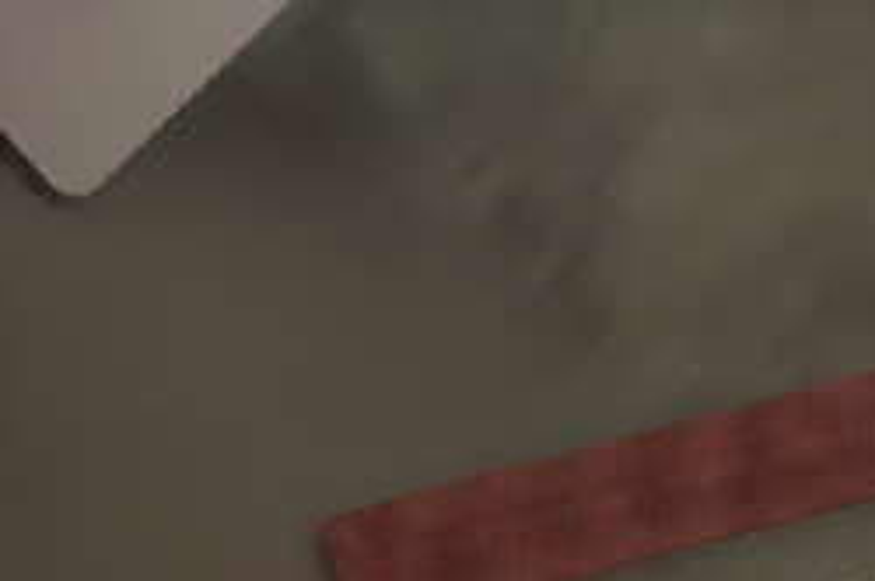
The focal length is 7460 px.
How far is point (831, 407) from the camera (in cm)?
131.4
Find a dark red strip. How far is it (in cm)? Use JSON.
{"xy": [432, 568], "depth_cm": 130.1}
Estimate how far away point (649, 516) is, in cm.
130.6
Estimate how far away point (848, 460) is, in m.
1.31
